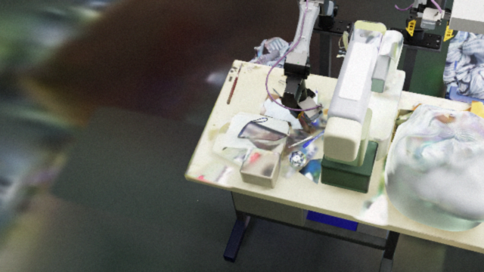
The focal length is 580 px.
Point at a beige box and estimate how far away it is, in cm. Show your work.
Position in the image: (265, 171)
Opposite edges: (242, 163), (279, 171)
Span in pixels = sqrt((279 - 242)**2 + (171 - 163)**2) = 38 px
True span ~ 13.1 cm
Depth = focal length * true span / span in pixels = 580 * 13.1 / 38 = 199.9 cm
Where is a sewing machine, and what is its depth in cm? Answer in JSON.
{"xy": [361, 97], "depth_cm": 167.9}
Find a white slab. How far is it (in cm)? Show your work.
Position in the image: (233, 153)
Opposite edges: (218, 132), (284, 148)
Span in pixels = sqrt((284 - 218)**2 + (148 - 132)**2) = 68 px
True span ~ 24.7 cm
Depth = focal length * true span / span in pixels = 580 * 24.7 / 68 = 210.7 cm
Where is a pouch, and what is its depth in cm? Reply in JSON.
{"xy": [255, 131], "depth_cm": 205.9}
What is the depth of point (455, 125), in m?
1.726
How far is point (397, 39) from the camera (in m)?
1.805
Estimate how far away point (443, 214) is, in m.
1.719
